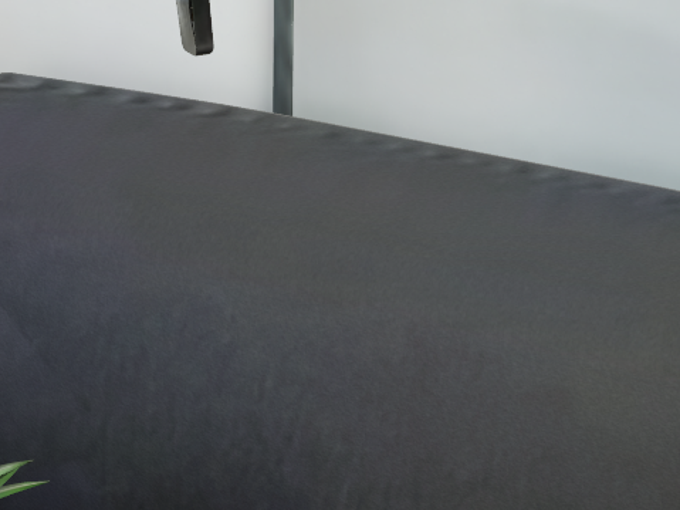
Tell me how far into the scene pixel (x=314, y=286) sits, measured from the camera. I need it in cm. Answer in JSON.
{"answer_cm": 202}
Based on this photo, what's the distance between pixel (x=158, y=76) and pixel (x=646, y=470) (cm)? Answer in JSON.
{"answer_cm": 66}
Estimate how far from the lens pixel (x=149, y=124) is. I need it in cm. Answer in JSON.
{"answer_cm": 221}
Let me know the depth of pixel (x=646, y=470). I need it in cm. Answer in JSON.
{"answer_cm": 195}
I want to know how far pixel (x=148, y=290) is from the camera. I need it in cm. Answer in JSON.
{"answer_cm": 207}
